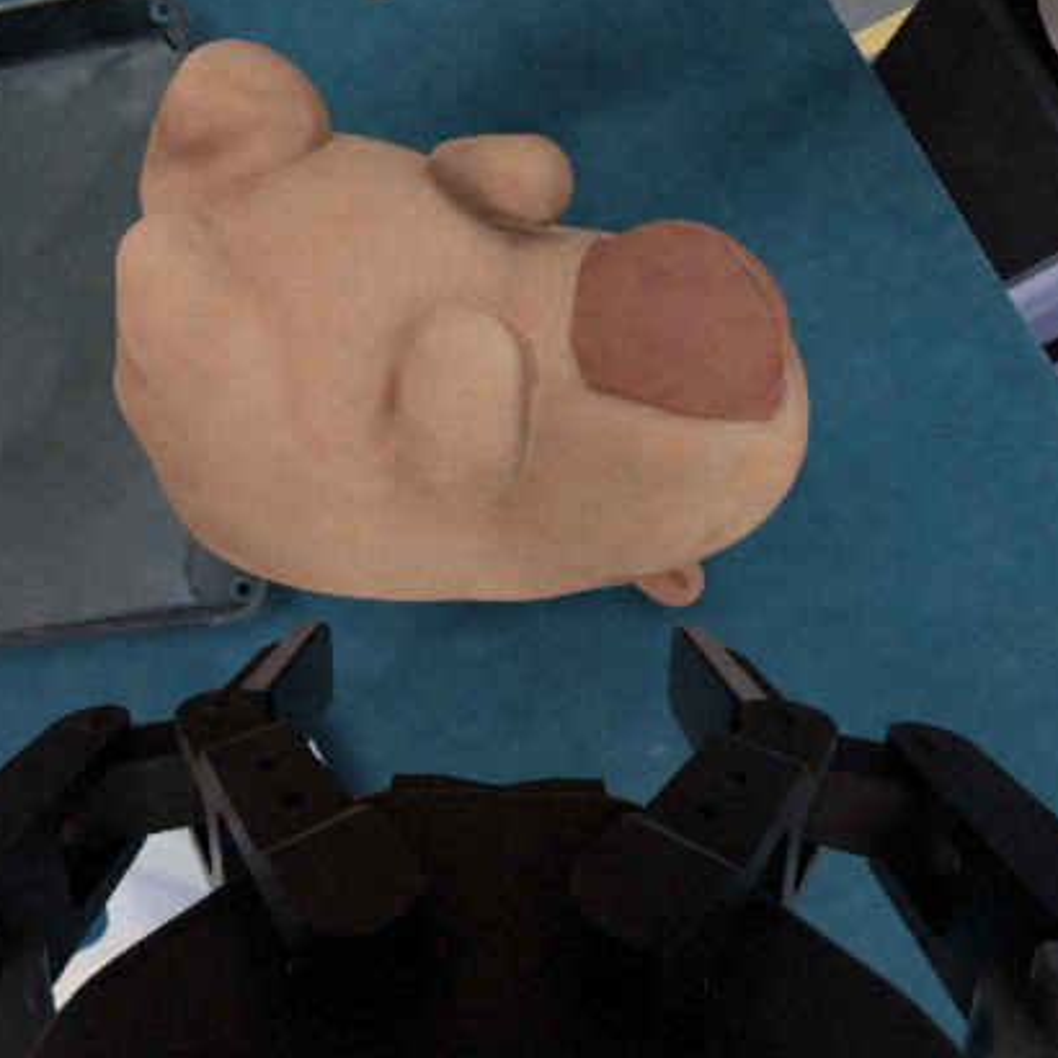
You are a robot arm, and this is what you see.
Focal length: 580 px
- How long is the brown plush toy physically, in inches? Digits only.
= 7.0
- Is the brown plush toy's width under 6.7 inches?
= yes
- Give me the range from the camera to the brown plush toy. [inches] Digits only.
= 5.3
